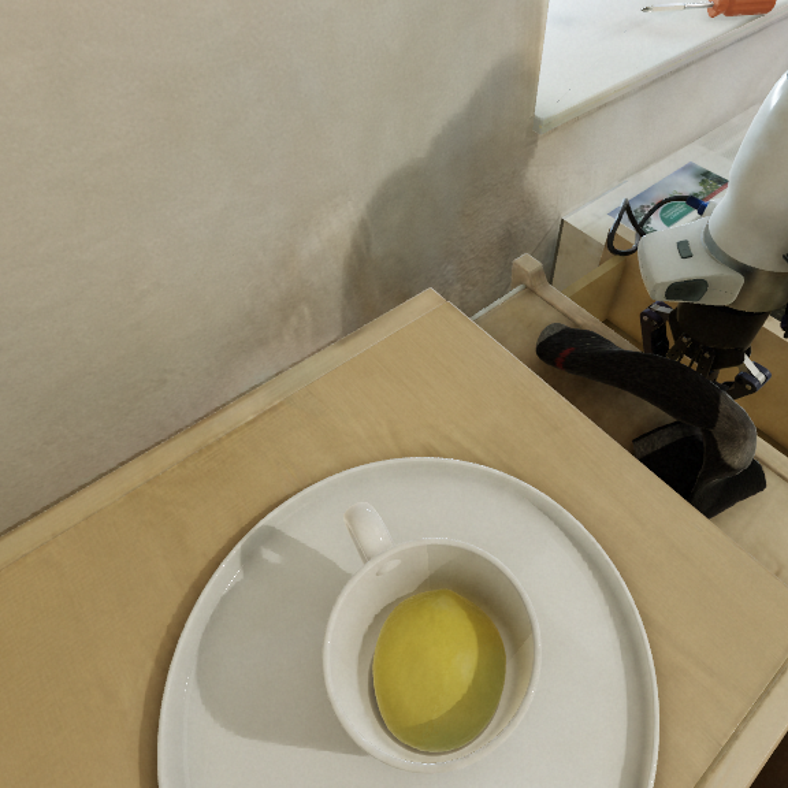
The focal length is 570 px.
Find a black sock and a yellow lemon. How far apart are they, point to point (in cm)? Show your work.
Black sock: at (706, 453), depth ≈ 39.9 cm
Yellow lemon: at (426, 680), depth ≈ 25.7 cm
Difference in the image plane ≈ 20.8 cm
Depth difference = 39.9 − 25.7 = 14.2 cm
Distance = √(difference in the image plane² + depth difference²) = √(20.8² + 14.2²) = 25.2 cm
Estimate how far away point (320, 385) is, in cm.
44.8
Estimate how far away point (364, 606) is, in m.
0.279
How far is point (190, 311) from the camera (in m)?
0.478
